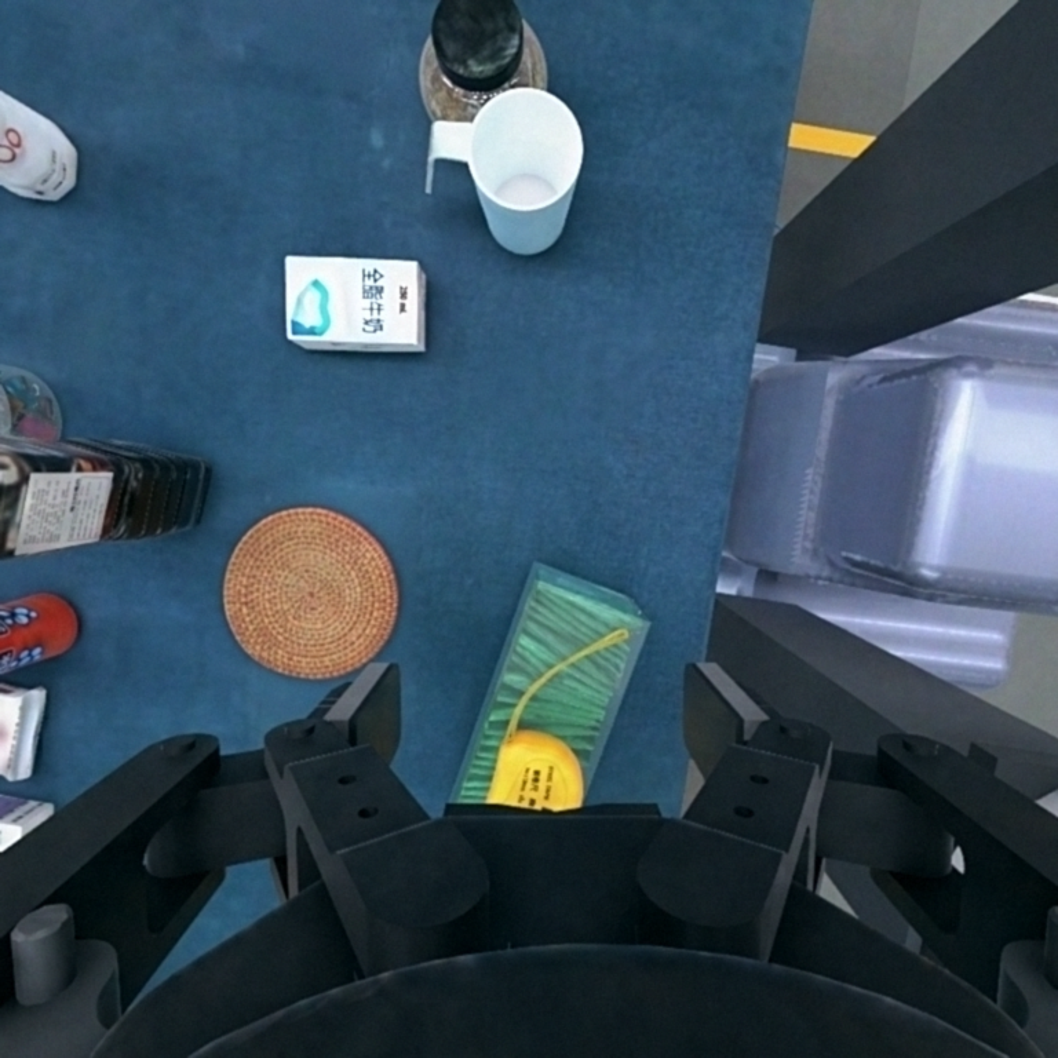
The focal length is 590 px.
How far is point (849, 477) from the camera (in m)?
0.625
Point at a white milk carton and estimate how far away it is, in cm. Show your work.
Location: (325, 320)
Edge pixels: (286, 302), (423, 306)
Span in pixels = √((423 - 286)² + (306 - 302)²) = 137 px
Physical span ≈ 10.8 cm
Depth = focal length · physical span / span in pixels = 590 · 10.8 / 137 = 46.5 cm
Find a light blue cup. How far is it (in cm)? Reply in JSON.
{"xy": [510, 148], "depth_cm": 45.9}
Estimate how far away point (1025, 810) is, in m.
0.081
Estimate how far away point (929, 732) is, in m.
0.407
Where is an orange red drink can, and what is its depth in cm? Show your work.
Location: (50, 635)
Edge pixels: (23, 598), (42, 659)
Span in pixels = √((42 - 23)² + (659 - 598)²) = 64 px
Physical span ≈ 5.6 cm
Depth = focal length · physical span / span in pixels = 590 · 5.6 / 64 = 51.6 cm
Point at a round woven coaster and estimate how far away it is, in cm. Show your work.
Location: (307, 569)
Edge pixels: (223, 593), (398, 593)
Span in pixels = 398 - 223 = 175 px
Physical span ≈ 15.8 cm
Depth = focal length · physical span / span in pixels = 590 · 15.8 / 175 = 53.3 cm
